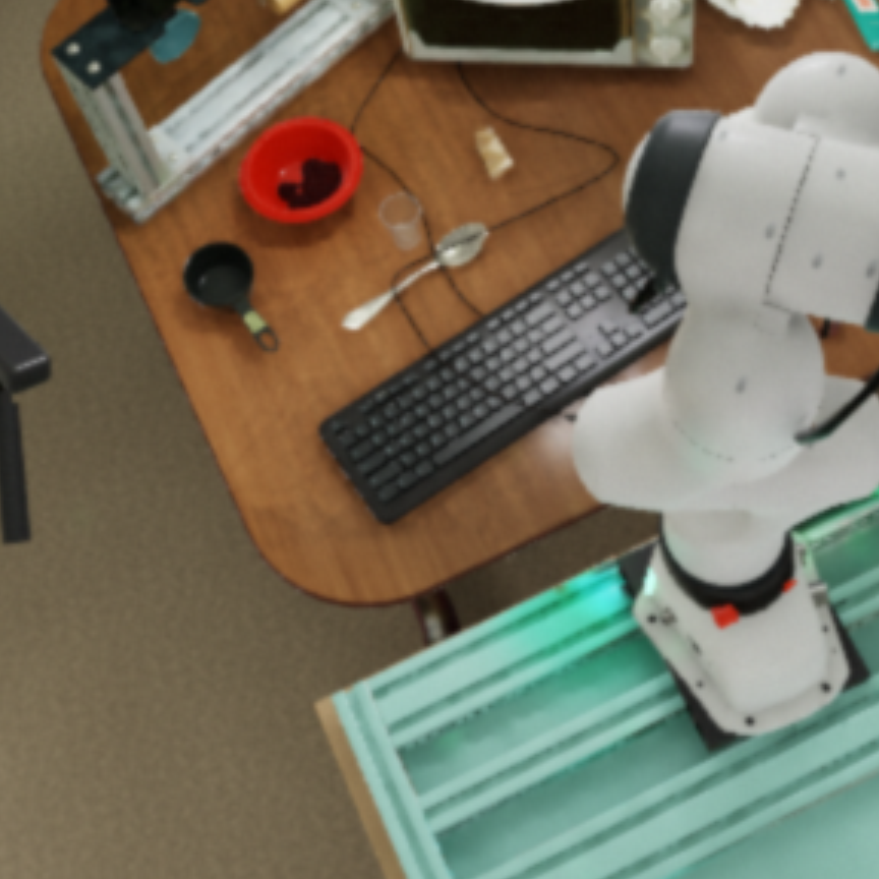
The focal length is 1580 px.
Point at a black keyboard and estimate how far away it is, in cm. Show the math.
Position in the image: (553, 349)
Endpoints: (473, 324), (540, 423)
Apparent size = sqrt((540 - 473)**2 + (423 - 324)**2) = 120 px
True size ~ 13.9 cm
Depth = focal length * true size / apparent size = 1580 * 13.9 / 120 = 183.0 cm
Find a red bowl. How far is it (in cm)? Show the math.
Position in the image: (300, 144)
Endpoints: (241, 189), (359, 150)
Apparent size = sqrt((359 - 241)**2 + (189 - 150)**2) = 124 px
True size ~ 14.8 cm
Depth = focal length * true size / apparent size = 1580 * 14.8 / 124 = 188.6 cm
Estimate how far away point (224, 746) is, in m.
2.354
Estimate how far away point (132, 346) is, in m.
2.729
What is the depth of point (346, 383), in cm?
178.9
